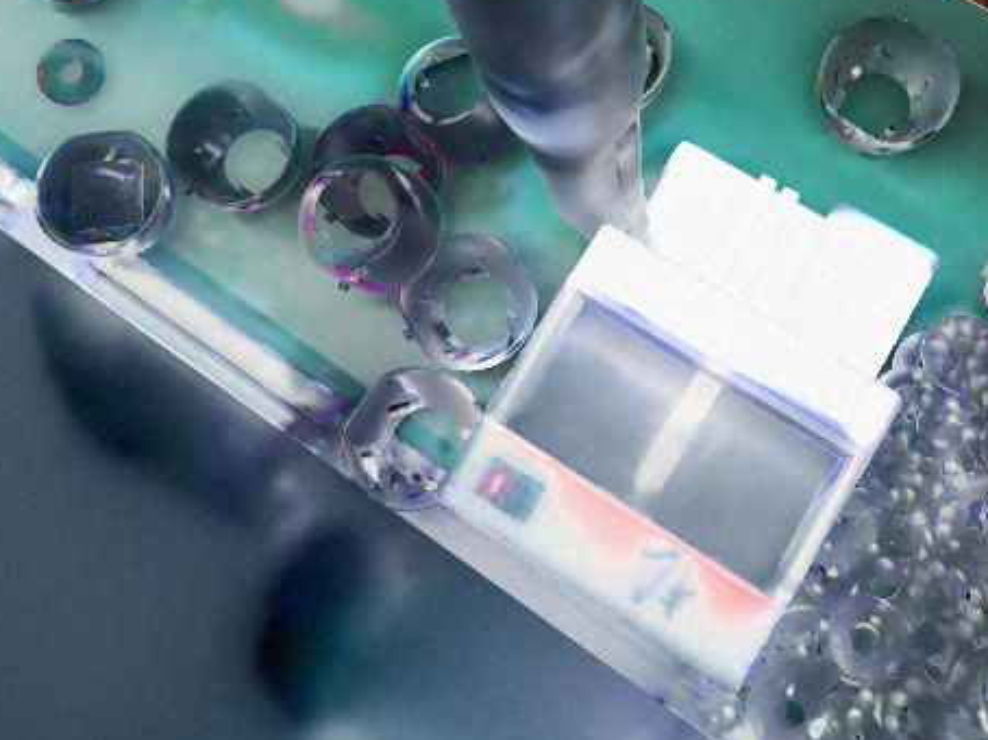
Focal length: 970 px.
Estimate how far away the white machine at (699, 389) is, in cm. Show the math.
Actual size: about 13.0 cm
Opposite edges: (555, 298), (854, 487)
Size in the image = sqrt((854 - 555)^2 + (487 - 298)^2) = 354 px
Distance = focal length * actual size / size in the image = 970 * 13.0 / 354 = 35.6 cm
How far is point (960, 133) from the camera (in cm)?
53.7
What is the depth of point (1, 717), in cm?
52.0
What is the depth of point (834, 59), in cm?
53.1
